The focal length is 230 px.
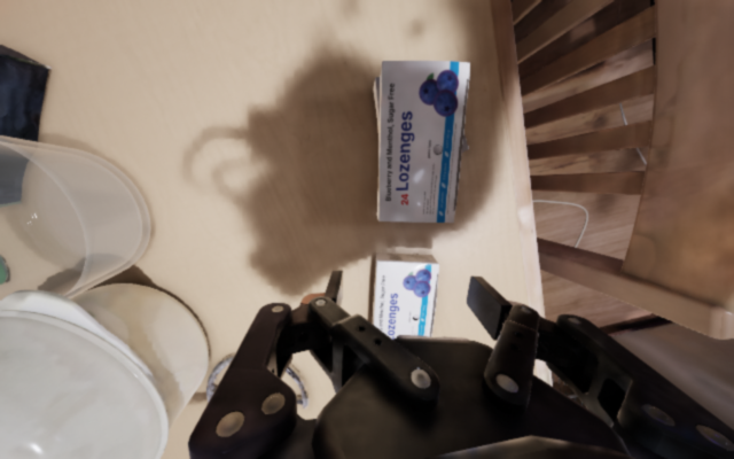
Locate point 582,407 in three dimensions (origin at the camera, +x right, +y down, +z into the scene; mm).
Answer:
(64, 53, 68)

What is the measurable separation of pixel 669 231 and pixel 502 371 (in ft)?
0.874

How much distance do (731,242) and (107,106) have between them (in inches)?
21.84

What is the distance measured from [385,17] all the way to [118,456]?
43.9 cm

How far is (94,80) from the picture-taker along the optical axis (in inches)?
8.84

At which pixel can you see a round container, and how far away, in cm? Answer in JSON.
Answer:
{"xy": [174, 363], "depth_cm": 23.7}

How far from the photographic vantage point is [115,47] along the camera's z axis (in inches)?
8.57

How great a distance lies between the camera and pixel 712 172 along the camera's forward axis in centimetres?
17.7

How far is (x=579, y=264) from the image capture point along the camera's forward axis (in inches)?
10.74

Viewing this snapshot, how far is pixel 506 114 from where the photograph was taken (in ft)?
0.748

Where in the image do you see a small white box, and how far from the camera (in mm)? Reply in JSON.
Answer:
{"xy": [421, 176], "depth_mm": 183}

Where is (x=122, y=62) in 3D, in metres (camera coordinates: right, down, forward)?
(-0.237, -0.162, 0.221)

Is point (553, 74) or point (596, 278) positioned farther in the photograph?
point (553, 74)

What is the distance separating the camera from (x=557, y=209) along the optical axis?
1027mm

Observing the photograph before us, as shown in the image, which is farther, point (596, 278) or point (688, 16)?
point (596, 278)

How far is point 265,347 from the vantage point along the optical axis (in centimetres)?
8.1

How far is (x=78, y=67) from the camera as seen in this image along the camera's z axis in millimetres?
222

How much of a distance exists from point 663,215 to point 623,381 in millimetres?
230

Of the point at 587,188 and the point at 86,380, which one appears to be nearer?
the point at 86,380
